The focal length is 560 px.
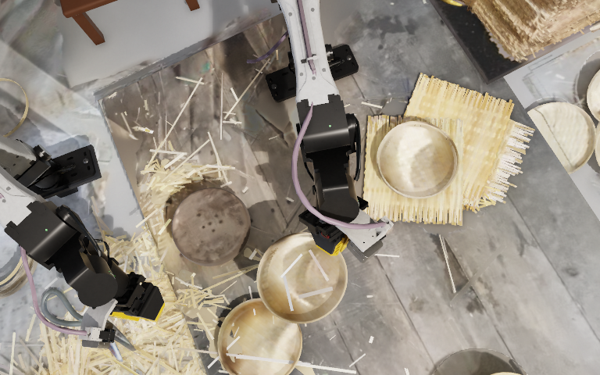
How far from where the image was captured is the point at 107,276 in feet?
2.696

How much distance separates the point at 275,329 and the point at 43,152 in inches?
22.79

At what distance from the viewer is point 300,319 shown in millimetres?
958

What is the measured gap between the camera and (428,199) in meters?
1.131

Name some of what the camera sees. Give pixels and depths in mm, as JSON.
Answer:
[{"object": "square bamboo mat", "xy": [484, 151], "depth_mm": 1149}, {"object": "round flat disc", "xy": [205, 216], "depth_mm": 1098}]

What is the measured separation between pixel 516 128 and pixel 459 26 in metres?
0.257

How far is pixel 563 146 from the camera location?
1.197 m

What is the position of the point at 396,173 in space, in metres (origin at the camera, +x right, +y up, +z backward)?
(0.196, 0.029, -1.143)

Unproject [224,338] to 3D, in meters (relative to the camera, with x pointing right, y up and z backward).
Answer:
(-0.148, -0.296, -1.101)

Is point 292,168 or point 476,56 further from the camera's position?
point 476,56

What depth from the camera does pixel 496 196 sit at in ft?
3.696

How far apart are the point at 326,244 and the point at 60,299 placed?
661mm

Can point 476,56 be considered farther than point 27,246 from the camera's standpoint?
Yes

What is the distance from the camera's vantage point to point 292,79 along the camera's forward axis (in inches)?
48.57

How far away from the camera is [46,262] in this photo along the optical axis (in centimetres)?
85.5

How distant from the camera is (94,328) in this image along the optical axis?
2.856ft

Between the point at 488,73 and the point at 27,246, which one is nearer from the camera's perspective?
the point at 27,246

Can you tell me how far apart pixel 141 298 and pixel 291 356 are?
0.319 meters
